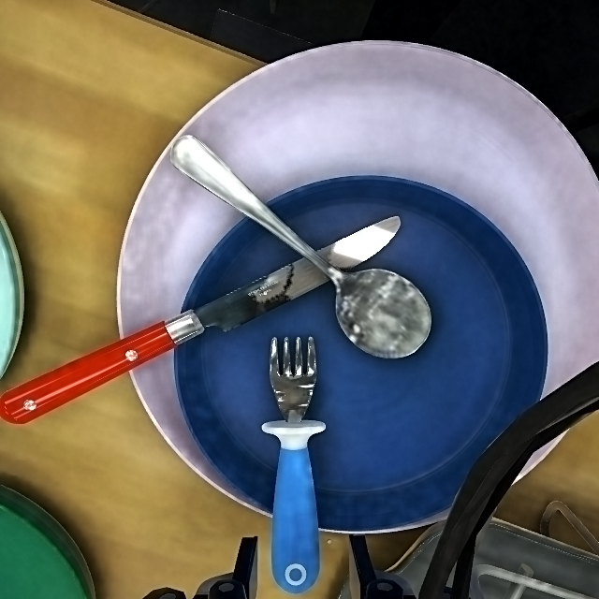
The distance from the camera to the silver spoon near (365,302) is twenty-two centimetres.
The red handled utensil near (138,343) sits twenty centimetres from the camera.
The depth of the blue handled utensil near (300,505) is twenty-one centimetres.
The camera sees the point at (370,81) at a depth of twenty centimetres.
The distance between the lens and the point at (36,510) is twenty-four centimetres.
From the viewpoint of this photo, the point at (534,247) is twenty-two centimetres away.
